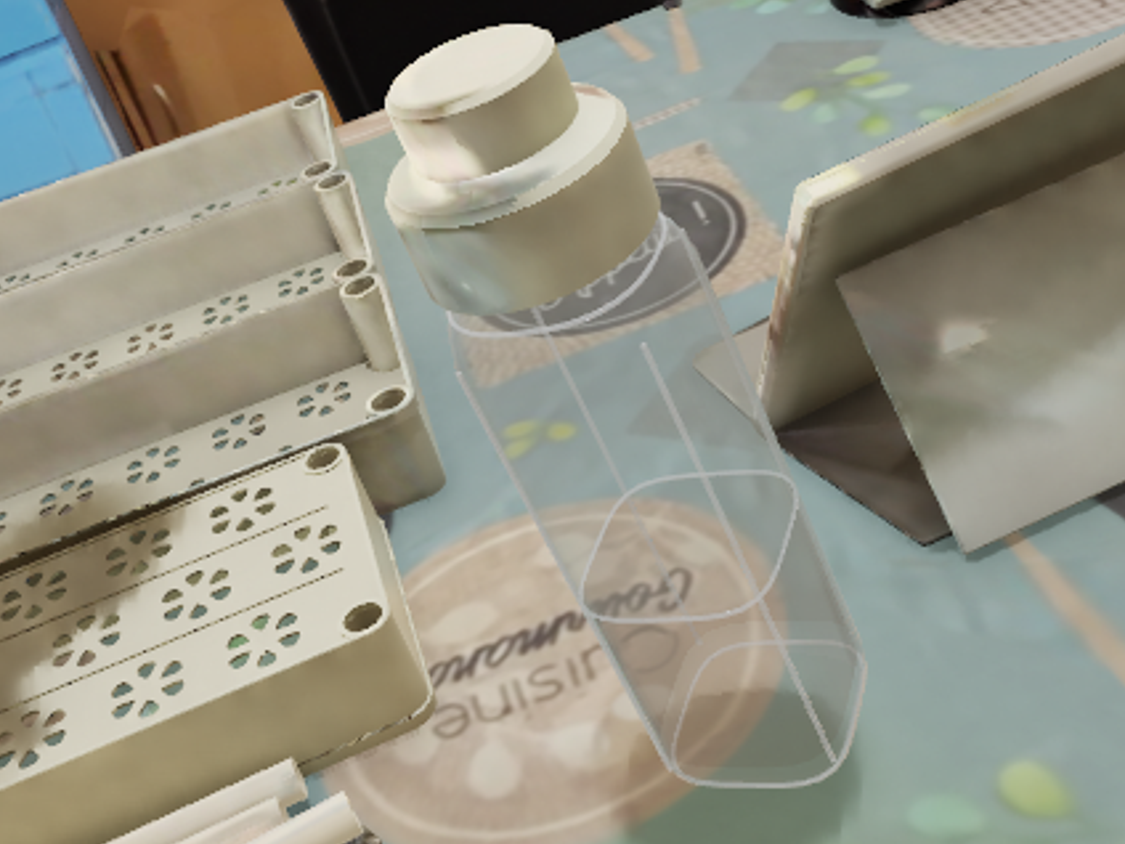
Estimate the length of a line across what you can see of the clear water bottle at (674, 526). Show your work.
True size ≈ 7.7 cm
Endpoints: (565, 578), (790, 472)
Size in the image = √((790 − 565)² + (578 − 472)²) = 249 px
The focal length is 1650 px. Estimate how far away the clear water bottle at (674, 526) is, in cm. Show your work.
Distance from the camera = focal length × true size ÷ size in the image = 1650 × 7.7 ÷ 249 = 51.0 cm
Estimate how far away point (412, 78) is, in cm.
44.0
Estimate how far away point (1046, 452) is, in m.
0.599
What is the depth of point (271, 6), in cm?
197.8
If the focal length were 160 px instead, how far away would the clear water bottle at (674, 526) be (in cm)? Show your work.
Distance from the camera = focal length × true size ÷ size in the image = 160 × 7.7 ÷ 249 = 4.9 cm
